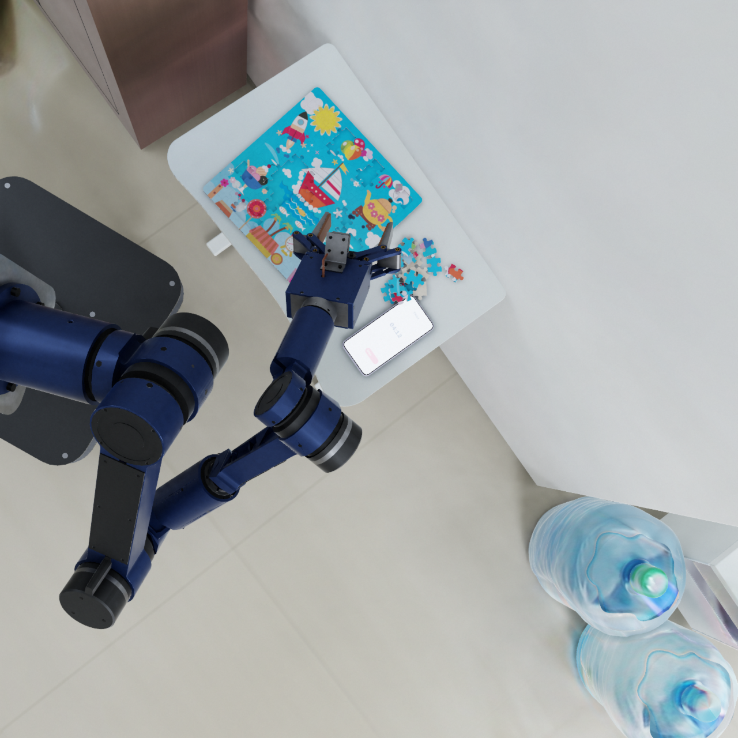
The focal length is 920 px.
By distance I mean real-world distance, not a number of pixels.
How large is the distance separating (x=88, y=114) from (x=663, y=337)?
1.757m

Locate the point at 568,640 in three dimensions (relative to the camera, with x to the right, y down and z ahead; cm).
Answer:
(55.8, 75.9, 256.9)

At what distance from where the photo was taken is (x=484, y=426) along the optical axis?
2573 millimetres

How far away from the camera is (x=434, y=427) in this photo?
8.376 feet

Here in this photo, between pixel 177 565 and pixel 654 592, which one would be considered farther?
pixel 177 565

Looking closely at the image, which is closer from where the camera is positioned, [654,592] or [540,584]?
[654,592]

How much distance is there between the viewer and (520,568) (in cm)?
256.3

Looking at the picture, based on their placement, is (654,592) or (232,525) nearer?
(654,592)

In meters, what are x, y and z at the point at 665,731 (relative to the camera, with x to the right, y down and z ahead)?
(0.712, 0.870, 2.208)

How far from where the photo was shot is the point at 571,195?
1.320m

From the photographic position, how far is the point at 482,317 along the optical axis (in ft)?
6.715

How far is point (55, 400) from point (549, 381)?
1.085 metres

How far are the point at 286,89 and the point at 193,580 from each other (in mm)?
1322

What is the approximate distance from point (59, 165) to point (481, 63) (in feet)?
4.979

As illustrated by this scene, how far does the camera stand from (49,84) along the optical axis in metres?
2.464

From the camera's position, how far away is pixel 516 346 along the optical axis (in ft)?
6.443

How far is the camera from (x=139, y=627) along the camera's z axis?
7.917ft
